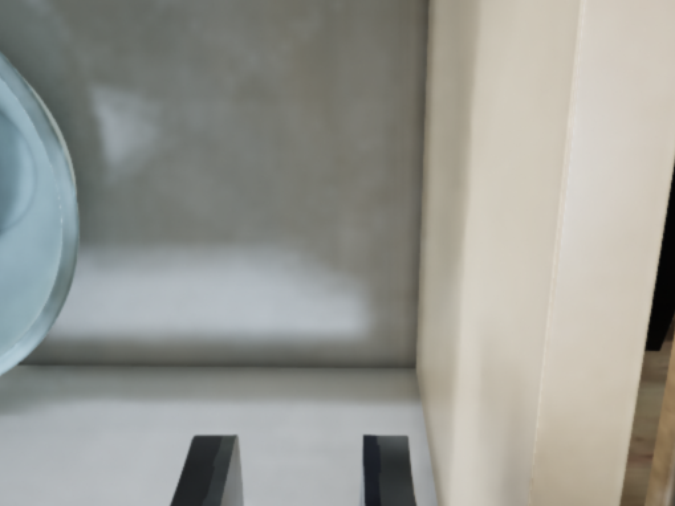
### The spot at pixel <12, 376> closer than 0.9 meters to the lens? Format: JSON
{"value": true}

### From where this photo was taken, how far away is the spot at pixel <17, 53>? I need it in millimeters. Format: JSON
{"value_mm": 338}

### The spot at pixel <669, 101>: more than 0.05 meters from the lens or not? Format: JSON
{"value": true}

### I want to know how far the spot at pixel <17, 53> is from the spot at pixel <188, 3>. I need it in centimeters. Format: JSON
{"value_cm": 9.1}

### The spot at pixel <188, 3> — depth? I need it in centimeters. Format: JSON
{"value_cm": 32.8}

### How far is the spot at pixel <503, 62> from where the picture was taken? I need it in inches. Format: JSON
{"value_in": 6.1}

